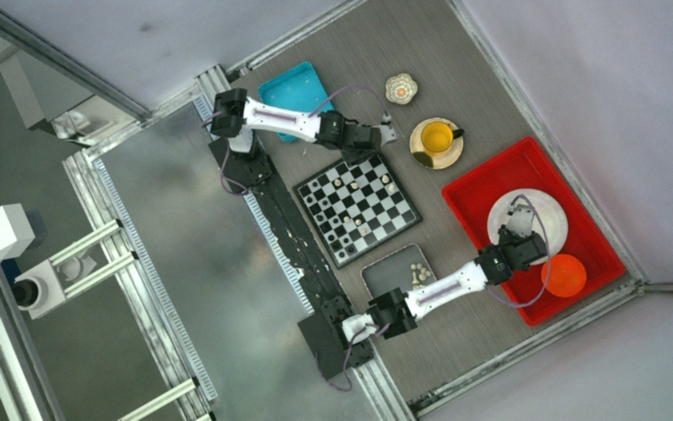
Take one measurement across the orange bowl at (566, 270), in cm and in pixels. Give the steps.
Real size ~ 11.3 cm
Edge pixels: (563, 297), (570, 255)
Size in the image = sqrt((570 - 563)**2 + (297 - 255)**2) = 43 px
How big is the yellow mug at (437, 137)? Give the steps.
Real size ~ 9.9 cm
Edge pixels: (424, 152), (448, 125)
Size in the image = sqrt((448 - 424)**2 + (152 - 125)**2) = 36 px
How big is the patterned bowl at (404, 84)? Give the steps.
Real size ~ 9.9 cm
Edge pixels: (388, 100), (411, 77)
Size in the image = sqrt((411 - 388)**2 + (100 - 77)**2) = 33 px
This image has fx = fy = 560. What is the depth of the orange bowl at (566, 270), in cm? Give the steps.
Depth = focal length * real size / size in the image = 560 * 11.3 / 43 = 147.2 cm
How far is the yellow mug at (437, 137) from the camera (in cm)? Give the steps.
Depth = focal length * real size / size in the image = 560 * 9.9 / 36 = 154.0 cm
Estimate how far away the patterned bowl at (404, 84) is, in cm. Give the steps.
Depth = focal length * real size / size in the image = 560 * 9.9 / 33 = 168.0 cm
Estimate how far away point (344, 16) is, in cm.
174.0
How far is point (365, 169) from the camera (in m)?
1.644
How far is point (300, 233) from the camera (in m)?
1.662
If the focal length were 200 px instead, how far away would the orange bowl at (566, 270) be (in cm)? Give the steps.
Depth = focal length * real size / size in the image = 200 * 11.3 / 43 = 52.6 cm
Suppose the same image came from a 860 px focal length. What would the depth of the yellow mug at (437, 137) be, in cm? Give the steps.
Depth = focal length * real size / size in the image = 860 * 9.9 / 36 = 236.5 cm
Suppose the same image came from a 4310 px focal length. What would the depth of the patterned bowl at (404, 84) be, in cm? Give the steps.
Depth = focal length * real size / size in the image = 4310 * 9.9 / 33 = 1293.0 cm
